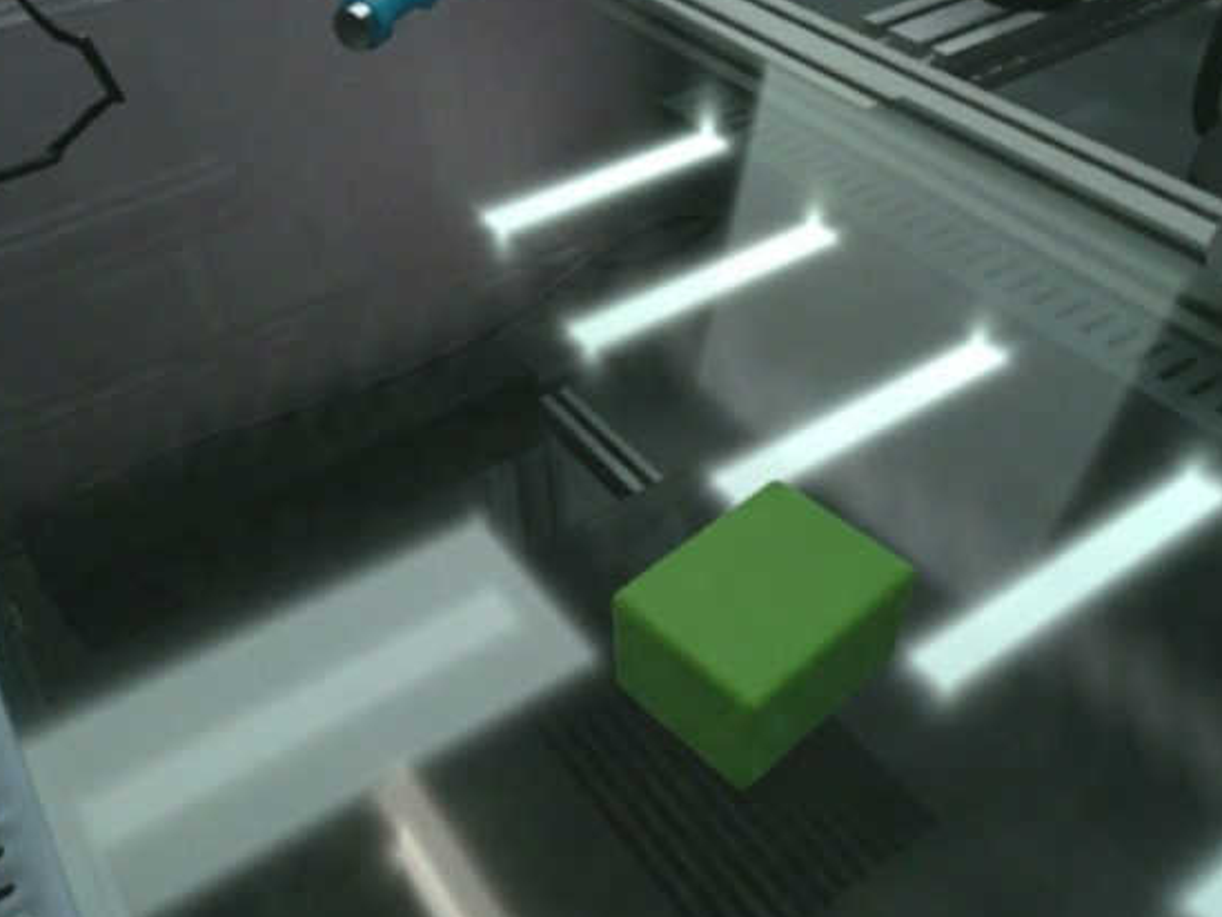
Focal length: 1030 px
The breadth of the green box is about 6.6 cm.
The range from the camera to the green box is 22.7 cm.
